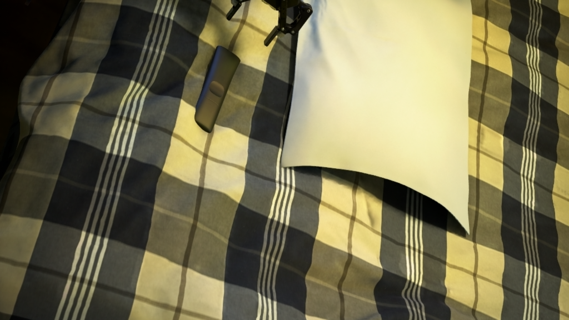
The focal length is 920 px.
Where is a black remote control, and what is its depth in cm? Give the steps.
Pixel: (219, 70)
Opposite edges: (202, 84), (226, 93)
Apparent size = sqrt((226 - 202)^2 + (93 - 84)^2) = 26 px
Real size ≈ 4.6 cm
Depth = focal length * real size / apparent size = 920 * 4.6 / 26 = 162.8 cm
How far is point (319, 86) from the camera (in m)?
1.735
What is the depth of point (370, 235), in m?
1.718
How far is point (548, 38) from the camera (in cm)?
233.2
